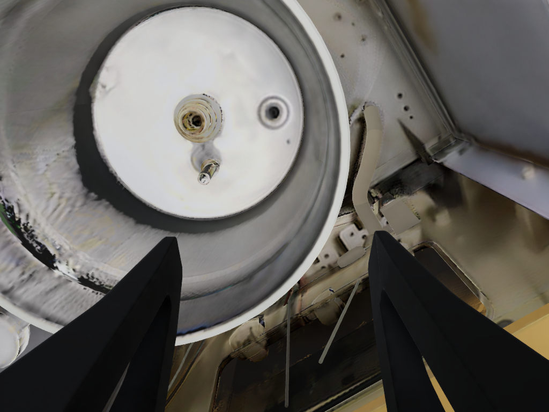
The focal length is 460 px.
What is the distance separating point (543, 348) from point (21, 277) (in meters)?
0.203

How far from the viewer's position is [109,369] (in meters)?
0.075

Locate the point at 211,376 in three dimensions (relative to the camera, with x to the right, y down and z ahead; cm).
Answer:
(-4.5, 12.2, 32.9)

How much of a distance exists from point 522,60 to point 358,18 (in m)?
0.176

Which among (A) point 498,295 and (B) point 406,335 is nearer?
(B) point 406,335

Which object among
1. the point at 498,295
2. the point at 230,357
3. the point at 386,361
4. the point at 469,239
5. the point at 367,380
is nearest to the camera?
the point at 386,361

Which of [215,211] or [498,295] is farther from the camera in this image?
[215,211]

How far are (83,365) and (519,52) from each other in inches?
8.37

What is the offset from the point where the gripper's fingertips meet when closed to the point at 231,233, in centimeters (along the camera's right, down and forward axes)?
(-2.8, 0.5, 17.1)

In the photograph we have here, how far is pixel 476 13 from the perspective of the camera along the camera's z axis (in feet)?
0.714

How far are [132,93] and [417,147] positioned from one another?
0.750ft

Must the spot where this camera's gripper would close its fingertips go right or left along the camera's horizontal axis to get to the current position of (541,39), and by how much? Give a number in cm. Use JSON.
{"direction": "right", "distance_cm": 10.6}

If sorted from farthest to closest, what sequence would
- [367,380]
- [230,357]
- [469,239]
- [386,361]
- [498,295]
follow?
[230,357] > [469,239] > [367,380] > [498,295] > [386,361]

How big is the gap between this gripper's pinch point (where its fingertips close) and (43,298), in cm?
11.6

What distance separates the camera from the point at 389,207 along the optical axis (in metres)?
0.343

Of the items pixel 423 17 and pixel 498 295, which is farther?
pixel 423 17

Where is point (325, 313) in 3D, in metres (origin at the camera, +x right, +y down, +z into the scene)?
(0.036, 0.076, 0.324)

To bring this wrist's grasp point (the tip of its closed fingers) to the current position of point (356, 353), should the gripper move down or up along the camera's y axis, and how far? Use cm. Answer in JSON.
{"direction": "down", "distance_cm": 8.0}

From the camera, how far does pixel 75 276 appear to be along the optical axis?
0.693 ft

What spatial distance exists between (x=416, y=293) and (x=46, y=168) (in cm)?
22.0

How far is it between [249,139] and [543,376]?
0.274 meters

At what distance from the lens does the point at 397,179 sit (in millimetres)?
399

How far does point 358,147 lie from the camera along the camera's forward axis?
1.244 feet

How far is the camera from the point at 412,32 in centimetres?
31.8

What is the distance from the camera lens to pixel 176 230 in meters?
0.306

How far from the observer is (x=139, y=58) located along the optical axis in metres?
0.307

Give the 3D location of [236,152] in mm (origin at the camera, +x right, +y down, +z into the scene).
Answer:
(-27, -38, 325)
